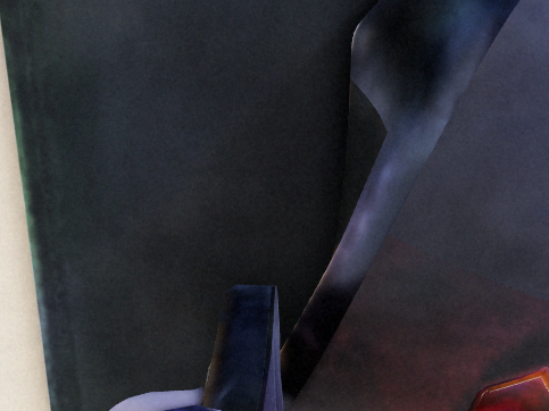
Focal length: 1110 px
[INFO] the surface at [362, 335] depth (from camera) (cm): 15
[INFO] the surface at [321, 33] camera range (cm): 17
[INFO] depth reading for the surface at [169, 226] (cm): 18
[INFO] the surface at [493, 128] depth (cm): 14
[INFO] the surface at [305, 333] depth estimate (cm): 16
